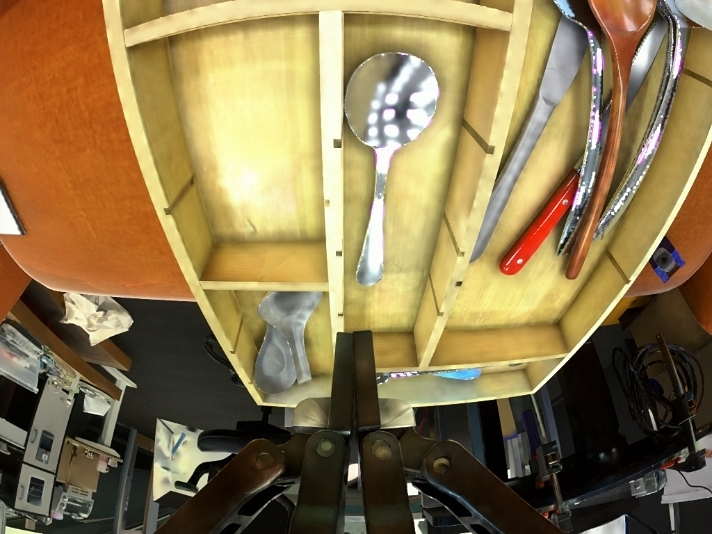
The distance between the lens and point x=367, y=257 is 0.196 meters.
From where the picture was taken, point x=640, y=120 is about 0.123 meters away.
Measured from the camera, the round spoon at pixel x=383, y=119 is 0.136 meters away.
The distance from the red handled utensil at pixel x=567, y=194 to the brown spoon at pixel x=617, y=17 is 0.105 meters.
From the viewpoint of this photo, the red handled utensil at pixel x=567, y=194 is 0.154 meters away.
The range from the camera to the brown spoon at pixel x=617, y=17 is 0.074 meters.
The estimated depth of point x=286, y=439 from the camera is 1.031 meters.
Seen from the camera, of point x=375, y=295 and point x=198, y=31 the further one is point x=375, y=295.
